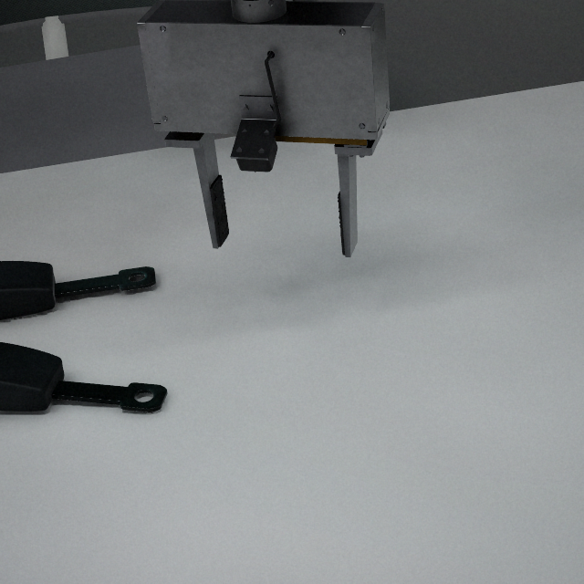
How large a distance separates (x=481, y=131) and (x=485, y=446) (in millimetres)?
462

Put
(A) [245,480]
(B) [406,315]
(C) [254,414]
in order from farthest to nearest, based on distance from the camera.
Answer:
(B) [406,315], (C) [254,414], (A) [245,480]

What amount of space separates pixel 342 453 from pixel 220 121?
248 mm

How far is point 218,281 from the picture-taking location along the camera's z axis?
1.094 m

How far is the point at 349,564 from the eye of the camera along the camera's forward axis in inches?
32.03

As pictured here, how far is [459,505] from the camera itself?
847 millimetres

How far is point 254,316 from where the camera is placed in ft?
3.436

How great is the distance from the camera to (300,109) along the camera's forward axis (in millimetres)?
908

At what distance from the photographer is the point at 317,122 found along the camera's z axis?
2.986ft

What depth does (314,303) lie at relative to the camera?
1.054 m

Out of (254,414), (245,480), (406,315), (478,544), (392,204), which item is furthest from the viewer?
(392,204)

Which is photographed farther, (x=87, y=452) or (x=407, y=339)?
(x=407, y=339)

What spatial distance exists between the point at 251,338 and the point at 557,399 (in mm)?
241

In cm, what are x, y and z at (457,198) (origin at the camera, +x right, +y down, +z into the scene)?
(14.7, -8.3, 117.0)

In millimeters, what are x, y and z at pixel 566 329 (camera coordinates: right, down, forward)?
(207, 29, 993)

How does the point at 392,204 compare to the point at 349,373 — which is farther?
the point at 392,204

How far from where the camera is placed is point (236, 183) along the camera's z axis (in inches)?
48.45

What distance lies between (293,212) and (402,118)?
0.200 metres

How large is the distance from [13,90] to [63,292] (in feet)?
3.733

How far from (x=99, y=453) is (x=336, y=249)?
30.0 centimetres

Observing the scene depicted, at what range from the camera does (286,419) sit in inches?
36.86

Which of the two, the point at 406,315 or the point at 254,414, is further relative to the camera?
the point at 406,315

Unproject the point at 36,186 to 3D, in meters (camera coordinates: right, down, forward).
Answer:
(-0.245, -0.101, 1.264)
